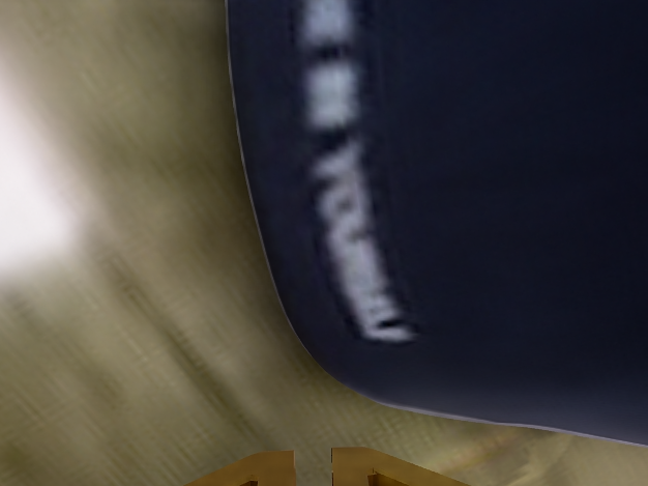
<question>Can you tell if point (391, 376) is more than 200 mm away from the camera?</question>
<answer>nope</answer>
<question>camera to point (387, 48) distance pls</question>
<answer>80 mm</answer>
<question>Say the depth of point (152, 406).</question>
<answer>126 mm</answer>
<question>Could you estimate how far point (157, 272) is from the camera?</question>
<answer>116 mm</answer>
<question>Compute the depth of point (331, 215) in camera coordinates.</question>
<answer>87 mm</answer>
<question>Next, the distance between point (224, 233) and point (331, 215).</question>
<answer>32 mm</answer>
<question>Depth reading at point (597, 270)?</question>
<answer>92 mm</answer>
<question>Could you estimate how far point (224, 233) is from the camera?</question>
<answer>115 mm</answer>
